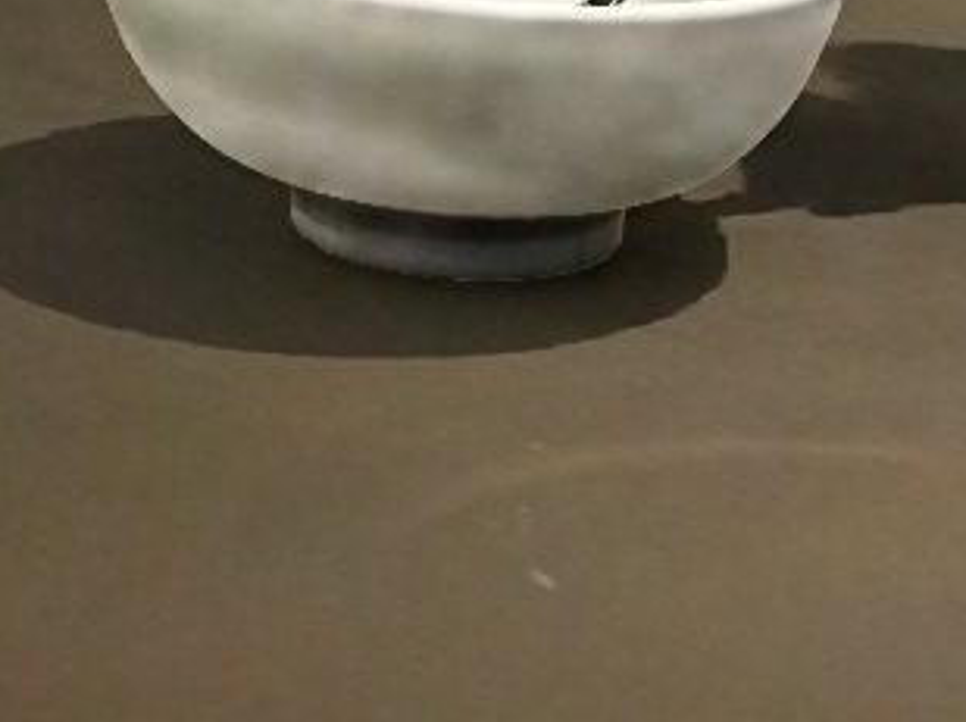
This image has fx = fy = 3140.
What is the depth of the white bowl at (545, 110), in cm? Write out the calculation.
Physical size ~ 14.1 cm
Edges: (115, 28), (803, 90)
Apparent size = sqrt((803 - 115)**2 + (90 - 28)**2) = 691 px
Distance from the camera = focal length * physical size / apparent size = 3140 * 14.1 / 691 = 64.1 cm
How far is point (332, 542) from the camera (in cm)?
53.6
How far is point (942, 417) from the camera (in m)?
0.626
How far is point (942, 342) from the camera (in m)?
0.668
